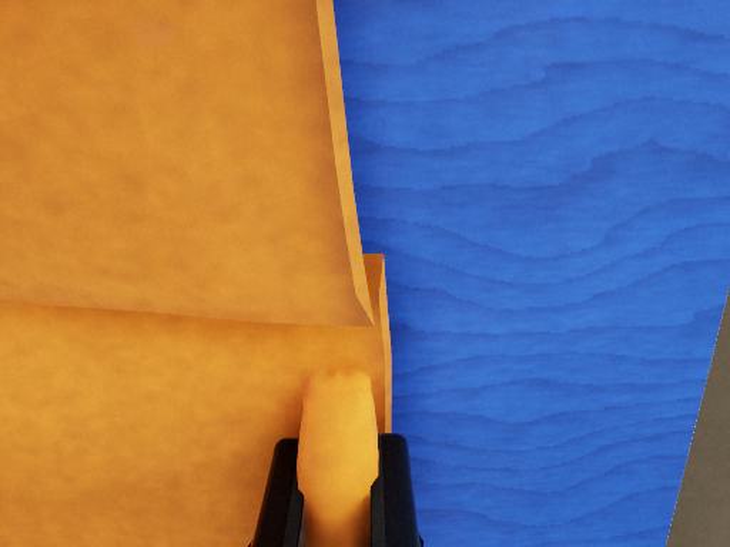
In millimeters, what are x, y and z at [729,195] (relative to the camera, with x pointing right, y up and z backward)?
(61, 13, -95)

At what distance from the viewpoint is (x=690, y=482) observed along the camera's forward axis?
230 mm

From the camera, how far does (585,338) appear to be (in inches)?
4.08

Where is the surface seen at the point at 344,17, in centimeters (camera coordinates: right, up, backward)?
(-0.3, 3.7, -8.2)

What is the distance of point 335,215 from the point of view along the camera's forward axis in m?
0.068

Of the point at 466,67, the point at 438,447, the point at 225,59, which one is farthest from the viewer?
the point at 438,447

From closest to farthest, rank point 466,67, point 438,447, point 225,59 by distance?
1. point 225,59
2. point 466,67
3. point 438,447

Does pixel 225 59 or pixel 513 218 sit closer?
pixel 225 59

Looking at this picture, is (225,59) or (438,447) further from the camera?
(438,447)

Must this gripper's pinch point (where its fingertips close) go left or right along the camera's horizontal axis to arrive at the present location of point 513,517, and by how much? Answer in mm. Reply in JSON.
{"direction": "right", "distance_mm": 35}

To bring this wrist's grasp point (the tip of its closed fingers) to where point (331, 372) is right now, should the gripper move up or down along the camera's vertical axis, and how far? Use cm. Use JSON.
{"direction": "up", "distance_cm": 2.1}

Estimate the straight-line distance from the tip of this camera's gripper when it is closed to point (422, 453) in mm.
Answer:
19

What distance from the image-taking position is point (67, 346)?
91mm

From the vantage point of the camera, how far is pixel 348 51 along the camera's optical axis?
8.4 cm

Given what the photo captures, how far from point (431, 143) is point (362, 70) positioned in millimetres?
15

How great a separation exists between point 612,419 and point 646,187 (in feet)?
0.149

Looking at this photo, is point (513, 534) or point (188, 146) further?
point (513, 534)

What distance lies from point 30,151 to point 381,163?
4.8cm

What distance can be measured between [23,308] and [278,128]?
0.055 meters

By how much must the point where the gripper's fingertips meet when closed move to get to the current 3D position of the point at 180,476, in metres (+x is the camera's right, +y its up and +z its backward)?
(-0.028, 0.001, 0.000)

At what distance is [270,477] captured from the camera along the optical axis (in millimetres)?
85

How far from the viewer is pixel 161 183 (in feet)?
0.229

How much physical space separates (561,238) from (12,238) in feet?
0.274

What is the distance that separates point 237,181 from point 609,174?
60mm

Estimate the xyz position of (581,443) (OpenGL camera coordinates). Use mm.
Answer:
(42, -33, -112)

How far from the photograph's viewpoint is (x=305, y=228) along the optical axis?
69 mm

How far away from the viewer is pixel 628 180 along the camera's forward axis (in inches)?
3.67
